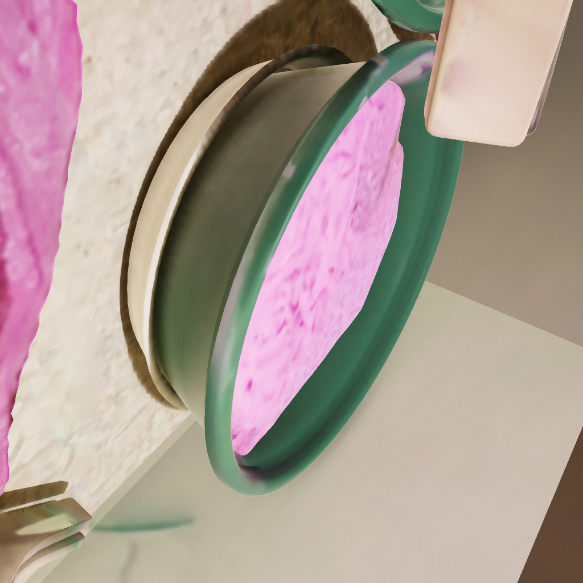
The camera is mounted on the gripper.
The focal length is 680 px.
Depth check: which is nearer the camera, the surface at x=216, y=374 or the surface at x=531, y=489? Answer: surface at x=216, y=374
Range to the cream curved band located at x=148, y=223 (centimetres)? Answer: 46.4
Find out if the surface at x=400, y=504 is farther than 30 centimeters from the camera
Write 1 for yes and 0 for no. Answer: 1
